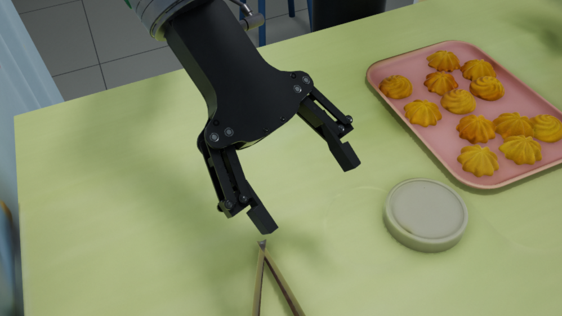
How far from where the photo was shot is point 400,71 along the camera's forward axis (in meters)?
0.622

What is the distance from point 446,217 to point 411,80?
0.228m

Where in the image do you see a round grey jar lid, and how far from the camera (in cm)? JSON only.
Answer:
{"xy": [437, 214], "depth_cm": 44.7}

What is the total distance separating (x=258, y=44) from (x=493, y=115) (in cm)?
153.0

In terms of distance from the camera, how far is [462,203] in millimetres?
453

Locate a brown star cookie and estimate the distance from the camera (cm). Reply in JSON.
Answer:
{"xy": [482, 134], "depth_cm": 52.3}

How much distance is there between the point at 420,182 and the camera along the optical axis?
475 millimetres

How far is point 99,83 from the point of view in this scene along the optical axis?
1840 mm

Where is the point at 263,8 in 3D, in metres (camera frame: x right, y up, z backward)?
(-0.068, 0.568, -1.761)

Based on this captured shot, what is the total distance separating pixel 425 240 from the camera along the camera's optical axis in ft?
1.400

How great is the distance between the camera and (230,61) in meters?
0.305

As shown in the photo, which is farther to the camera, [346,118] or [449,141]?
[449,141]

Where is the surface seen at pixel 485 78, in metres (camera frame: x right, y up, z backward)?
(0.256, 0.099, -0.582)

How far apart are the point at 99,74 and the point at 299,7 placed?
0.947m

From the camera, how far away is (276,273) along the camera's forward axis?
1.325 ft

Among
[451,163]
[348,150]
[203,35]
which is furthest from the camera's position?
[451,163]

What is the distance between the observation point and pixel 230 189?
0.292 metres

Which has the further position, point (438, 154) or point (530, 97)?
point (530, 97)

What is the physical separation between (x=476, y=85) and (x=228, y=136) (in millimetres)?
408

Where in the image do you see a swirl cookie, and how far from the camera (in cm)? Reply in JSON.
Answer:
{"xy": [543, 128], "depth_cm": 52.1}
